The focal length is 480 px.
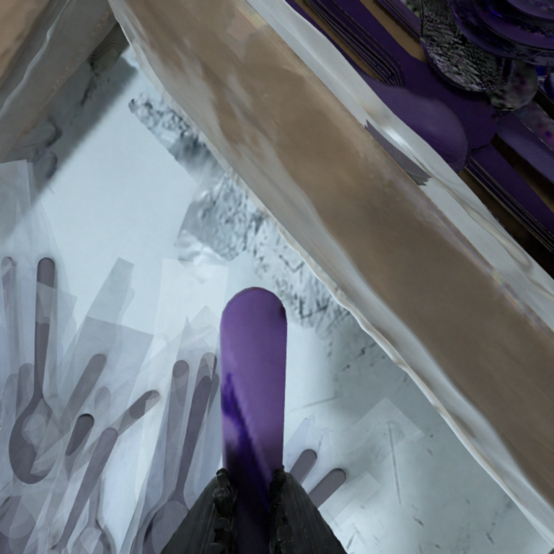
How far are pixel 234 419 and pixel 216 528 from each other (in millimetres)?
17

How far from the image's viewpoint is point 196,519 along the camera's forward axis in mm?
70

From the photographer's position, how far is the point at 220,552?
0.06 m

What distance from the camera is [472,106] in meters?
0.23

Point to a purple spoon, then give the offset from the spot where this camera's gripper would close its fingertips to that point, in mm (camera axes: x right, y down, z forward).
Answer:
(256, 363), offset (1, -29, -15)

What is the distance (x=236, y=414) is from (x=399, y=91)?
0.572ft

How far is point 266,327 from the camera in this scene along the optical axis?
0.08 meters

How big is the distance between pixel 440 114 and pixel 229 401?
0.17 m

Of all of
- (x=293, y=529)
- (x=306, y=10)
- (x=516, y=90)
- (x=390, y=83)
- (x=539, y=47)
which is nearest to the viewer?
(x=293, y=529)

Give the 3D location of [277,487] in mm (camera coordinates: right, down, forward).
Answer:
(0, 36, 82)

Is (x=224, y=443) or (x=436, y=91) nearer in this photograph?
(x=224, y=443)

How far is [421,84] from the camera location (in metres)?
0.24

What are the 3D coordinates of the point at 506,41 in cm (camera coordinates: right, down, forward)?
(9.3, -9.5, 19.2)

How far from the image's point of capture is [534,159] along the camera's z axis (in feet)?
0.76

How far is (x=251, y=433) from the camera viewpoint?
81 mm

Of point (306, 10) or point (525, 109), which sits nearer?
point (525, 109)

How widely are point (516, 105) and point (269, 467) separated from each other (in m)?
0.22

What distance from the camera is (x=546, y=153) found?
230 mm

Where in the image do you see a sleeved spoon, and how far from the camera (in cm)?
(22,359), 32.1 cm
